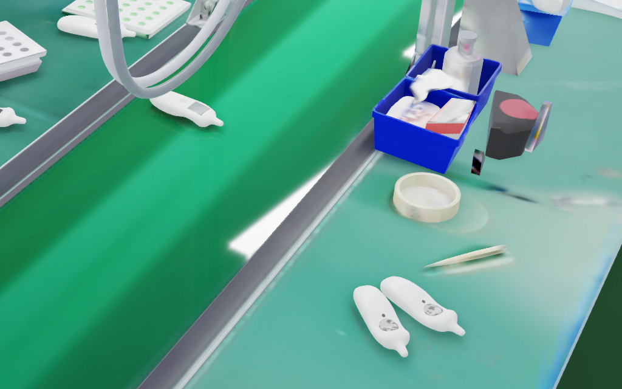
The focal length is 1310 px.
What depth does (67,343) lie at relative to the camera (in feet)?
4.608

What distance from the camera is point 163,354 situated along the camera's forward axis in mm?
1403

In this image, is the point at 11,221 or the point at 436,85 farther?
the point at 436,85

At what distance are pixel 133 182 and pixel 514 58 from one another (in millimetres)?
636

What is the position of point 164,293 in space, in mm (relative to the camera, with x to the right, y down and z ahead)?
(-166, 112, 1489)

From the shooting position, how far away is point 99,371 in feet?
4.504

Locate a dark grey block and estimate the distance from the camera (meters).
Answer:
(512,123), 1.758 meters

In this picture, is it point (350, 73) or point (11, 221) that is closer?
point (11, 221)

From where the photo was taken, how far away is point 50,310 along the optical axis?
144.6cm

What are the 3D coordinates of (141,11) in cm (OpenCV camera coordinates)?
(-26.1, -28.2, 201.5)

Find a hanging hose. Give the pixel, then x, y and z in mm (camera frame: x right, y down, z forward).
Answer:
(171, 65), at (-130, -120, 1222)

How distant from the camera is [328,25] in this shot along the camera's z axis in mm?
2076

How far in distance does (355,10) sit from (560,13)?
1.089ft

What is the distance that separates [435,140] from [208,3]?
0.501m

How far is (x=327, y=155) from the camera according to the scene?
5.770ft

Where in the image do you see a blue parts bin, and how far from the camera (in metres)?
(433, 156), 1.720 metres

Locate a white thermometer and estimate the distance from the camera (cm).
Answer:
(185, 110), 178.3 cm

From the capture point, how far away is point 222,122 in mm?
1779

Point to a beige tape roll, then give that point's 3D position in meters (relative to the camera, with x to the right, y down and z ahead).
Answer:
(444,198), at (0.172, 0.005, 1.683)

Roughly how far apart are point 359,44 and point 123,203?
56.6 centimetres

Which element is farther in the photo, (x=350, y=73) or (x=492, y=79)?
(x=350, y=73)

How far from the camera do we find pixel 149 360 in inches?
54.86
